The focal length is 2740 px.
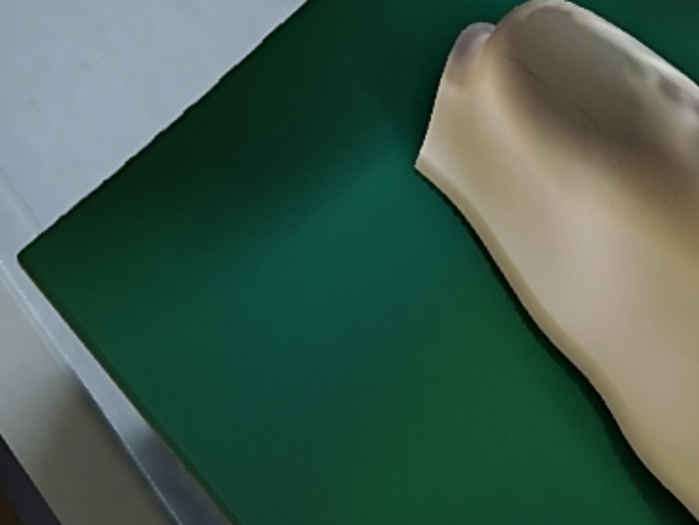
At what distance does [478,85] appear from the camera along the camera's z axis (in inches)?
11.88

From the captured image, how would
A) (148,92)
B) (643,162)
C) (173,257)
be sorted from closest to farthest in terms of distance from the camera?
(643,162)
(173,257)
(148,92)

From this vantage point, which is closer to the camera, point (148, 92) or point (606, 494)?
point (606, 494)

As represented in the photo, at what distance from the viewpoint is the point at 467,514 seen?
30.6cm

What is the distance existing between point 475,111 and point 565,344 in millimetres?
28

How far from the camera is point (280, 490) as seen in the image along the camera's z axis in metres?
0.310

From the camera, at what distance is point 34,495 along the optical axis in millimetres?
436

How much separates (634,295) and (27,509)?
164 millimetres

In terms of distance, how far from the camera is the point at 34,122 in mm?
445

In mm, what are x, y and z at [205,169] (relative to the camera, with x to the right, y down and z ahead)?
(-17, -11, 317)

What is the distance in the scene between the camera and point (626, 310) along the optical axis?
0.299 metres

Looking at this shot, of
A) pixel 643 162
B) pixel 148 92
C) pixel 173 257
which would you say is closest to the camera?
pixel 643 162

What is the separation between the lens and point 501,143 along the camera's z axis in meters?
0.302

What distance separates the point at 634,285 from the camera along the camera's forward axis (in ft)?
0.975

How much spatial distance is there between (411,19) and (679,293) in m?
0.048

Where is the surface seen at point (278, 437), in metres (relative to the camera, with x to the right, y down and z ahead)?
(-0.008, 0.020, 0.311)

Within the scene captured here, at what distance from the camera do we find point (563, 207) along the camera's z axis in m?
0.300

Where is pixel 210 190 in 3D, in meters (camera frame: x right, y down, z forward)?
(-0.016, -0.008, 0.316)

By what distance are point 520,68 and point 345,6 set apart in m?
0.028

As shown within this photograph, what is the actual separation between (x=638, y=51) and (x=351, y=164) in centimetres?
3.9

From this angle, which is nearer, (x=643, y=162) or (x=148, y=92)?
(x=643, y=162)

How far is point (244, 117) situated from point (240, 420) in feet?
0.116
